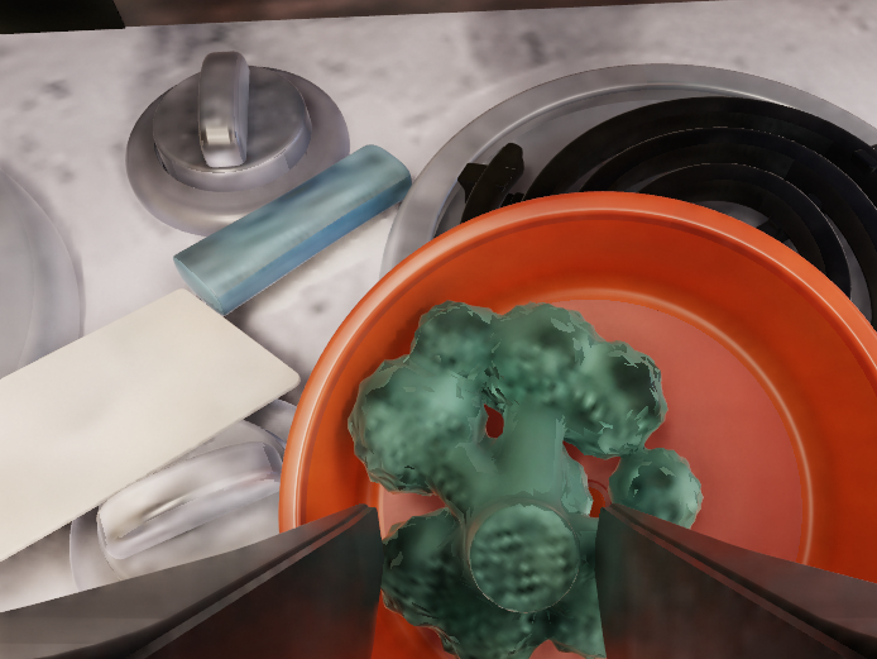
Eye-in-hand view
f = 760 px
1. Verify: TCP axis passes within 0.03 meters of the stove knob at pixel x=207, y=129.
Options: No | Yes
No
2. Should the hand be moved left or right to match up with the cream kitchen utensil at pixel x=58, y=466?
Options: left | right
left
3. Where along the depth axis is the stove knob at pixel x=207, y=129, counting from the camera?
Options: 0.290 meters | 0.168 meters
0.168 meters
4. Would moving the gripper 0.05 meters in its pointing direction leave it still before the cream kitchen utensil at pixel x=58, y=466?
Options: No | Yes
No
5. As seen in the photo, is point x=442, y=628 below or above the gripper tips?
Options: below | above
below
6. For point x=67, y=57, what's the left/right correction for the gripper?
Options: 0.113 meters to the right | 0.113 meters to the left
0.113 meters to the left
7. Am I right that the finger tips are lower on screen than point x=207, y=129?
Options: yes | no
yes
